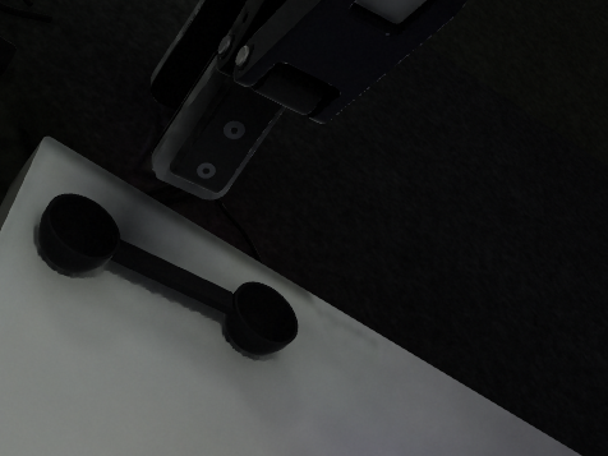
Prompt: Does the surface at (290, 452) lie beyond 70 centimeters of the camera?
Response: no

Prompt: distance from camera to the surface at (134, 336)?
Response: around 40 centimeters

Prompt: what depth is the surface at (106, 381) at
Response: around 38 centimeters

